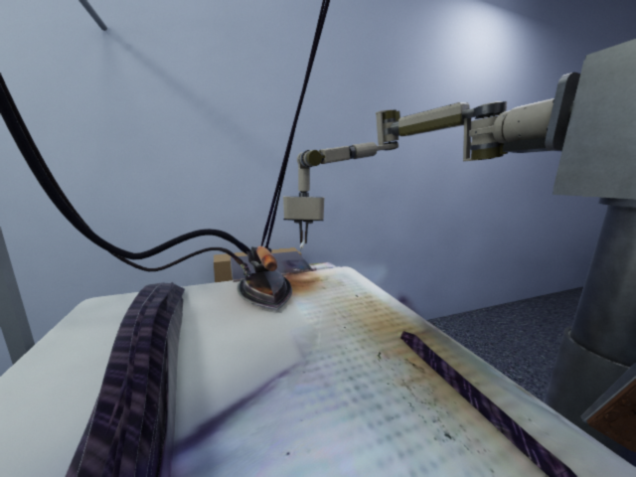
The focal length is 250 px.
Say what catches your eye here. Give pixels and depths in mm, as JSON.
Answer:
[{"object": "purple striped necktie", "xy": [549, 468], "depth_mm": 317}, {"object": "dark clothes iron", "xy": [267, 290], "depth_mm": 713}]

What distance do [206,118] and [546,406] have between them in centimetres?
167.3

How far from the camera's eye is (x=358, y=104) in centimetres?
164.2

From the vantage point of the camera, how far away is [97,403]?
0.298 meters

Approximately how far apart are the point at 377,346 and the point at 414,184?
1661mm

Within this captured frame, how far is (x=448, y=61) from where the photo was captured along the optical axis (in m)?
1.790

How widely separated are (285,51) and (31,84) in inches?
47.65

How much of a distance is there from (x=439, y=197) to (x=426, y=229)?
0.915 feet

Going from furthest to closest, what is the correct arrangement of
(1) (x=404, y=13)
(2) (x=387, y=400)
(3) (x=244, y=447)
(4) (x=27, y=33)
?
1. (1) (x=404, y=13)
2. (4) (x=27, y=33)
3. (2) (x=387, y=400)
4. (3) (x=244, y=447)

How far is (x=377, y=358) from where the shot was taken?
1.682 ft

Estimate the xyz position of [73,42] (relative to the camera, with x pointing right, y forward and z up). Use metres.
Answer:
(-1.116, 1.132, 0.894)

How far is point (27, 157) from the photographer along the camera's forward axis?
1.892ft

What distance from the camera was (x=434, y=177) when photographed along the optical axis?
1987 millimetres

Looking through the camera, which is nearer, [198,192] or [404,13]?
[198,192]

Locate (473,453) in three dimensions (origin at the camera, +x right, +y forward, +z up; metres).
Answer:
(0.211, 0.337, -0.292)

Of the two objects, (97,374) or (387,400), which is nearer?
(387,400)

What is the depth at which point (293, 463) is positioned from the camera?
32.1 cm

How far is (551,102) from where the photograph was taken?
578 mm
